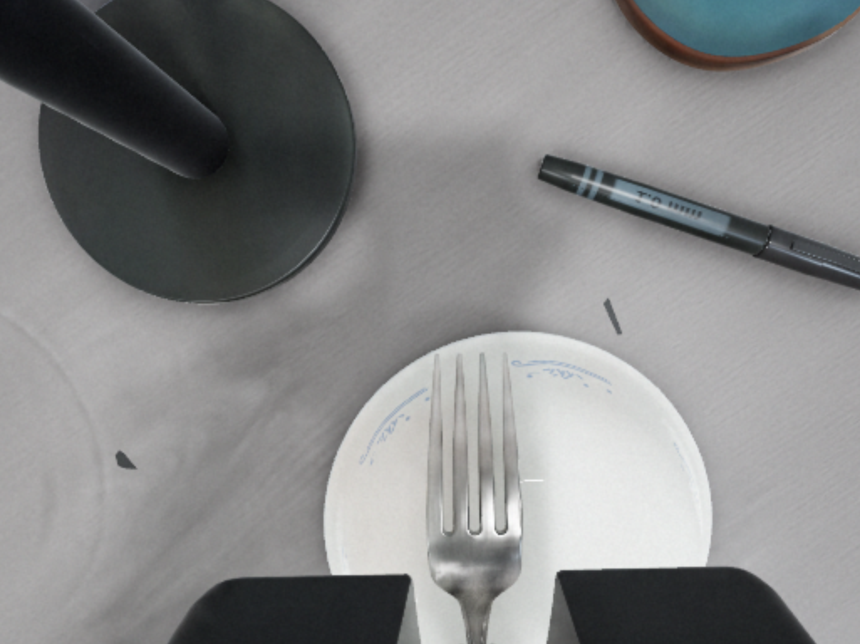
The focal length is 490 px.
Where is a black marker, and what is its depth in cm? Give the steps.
Pixel: (733, 225)
Opposite edges: (539, 166), (766, 242)
Size in pixels = sqrt((766 - 539)**2 + (242 - 166)**2) = 239 px
Actual size ~ 8.8 cm
Distance = focal length * actual size / size in pixels = 490 * 8.8 / 239 = 18.0 cm
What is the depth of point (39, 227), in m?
0.193
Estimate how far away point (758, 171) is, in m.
0.192
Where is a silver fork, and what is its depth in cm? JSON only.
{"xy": [480, 574], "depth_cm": 12.4}
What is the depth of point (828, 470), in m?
0.201
